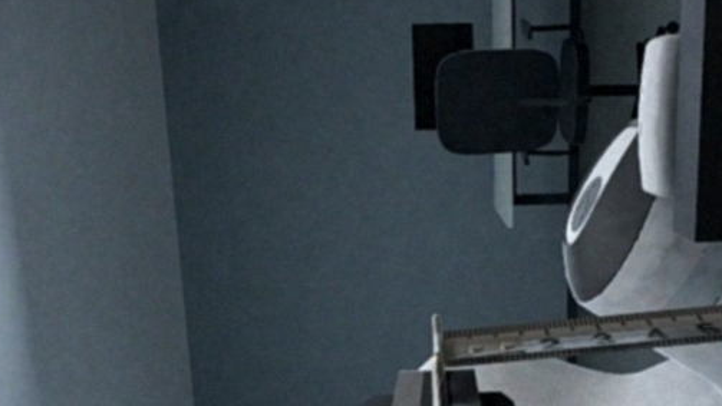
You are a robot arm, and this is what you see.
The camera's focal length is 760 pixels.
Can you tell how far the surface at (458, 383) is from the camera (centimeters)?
14.1
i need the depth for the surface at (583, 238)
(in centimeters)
37.0
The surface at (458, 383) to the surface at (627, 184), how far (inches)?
9.7
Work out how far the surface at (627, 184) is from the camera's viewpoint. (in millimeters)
357
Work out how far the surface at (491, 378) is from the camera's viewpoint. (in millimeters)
520
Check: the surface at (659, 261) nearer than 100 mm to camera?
Nope
